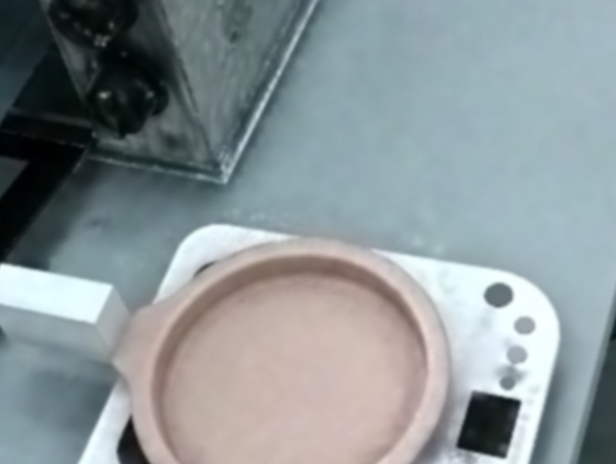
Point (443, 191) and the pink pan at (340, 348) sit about 12 centimetres from each other.
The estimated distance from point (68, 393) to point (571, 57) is 31 centimetres.
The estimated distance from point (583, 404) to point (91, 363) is 23 centimetres.
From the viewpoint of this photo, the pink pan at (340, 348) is 55 centimetres away.
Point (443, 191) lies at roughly 63 centimetres from the camera.
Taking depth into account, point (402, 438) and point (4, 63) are 27 centimetres apart.
